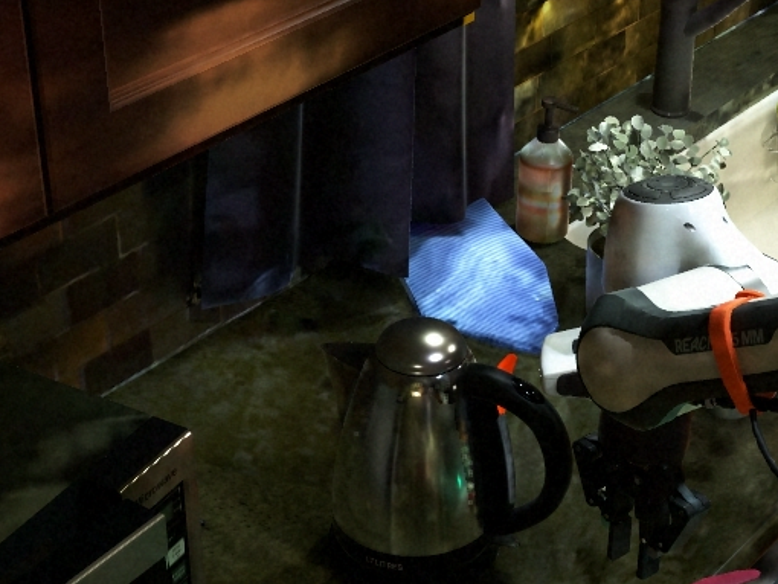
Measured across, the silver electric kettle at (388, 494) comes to 21 centimetres.
